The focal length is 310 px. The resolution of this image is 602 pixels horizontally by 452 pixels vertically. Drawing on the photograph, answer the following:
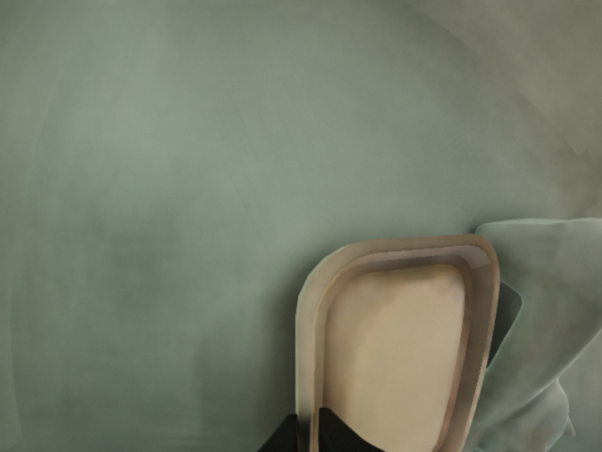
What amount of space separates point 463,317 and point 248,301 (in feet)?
0.29

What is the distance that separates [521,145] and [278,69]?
0.15m

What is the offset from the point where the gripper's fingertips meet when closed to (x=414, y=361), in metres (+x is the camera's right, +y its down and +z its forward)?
(0.040, -0.015, 0.016)

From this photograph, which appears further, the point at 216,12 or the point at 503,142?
the point at 503,142

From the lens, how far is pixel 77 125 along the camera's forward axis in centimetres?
7.7

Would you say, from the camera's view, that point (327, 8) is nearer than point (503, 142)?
Yes

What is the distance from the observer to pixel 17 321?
6.8 cm

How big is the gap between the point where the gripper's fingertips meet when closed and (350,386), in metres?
0.02

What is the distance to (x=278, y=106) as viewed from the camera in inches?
4.20

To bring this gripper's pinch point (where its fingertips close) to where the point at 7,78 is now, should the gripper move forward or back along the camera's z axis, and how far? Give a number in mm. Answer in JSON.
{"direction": "back", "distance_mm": 36}

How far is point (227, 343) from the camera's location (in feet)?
0.35

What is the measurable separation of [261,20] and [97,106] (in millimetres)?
68

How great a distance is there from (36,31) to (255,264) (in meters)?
0.11

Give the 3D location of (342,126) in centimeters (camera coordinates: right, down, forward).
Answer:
(1.6, -3.8, 11.6)

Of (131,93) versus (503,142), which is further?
(503,142)

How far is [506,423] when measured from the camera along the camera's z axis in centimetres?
12.0

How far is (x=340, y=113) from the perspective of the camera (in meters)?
0.12

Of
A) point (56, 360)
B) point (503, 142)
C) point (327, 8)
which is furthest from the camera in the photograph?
point (503, 142)

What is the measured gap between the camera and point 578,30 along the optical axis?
8.9 cm

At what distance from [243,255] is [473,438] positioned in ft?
0.54

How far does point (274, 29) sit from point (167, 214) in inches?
3.11

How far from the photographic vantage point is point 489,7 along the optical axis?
0.338 ft

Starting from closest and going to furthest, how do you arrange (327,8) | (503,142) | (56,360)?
(56,360), (327,8), (503,142)

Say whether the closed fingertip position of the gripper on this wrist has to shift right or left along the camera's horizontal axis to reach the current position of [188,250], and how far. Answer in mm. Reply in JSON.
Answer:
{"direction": "left", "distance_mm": 40}

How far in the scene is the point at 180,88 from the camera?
9.3cm

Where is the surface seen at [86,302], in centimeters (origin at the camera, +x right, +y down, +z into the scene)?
(-7.2, 2.6, 8.5)

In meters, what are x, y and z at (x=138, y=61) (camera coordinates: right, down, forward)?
(-0.055, -0.056, 0.086)
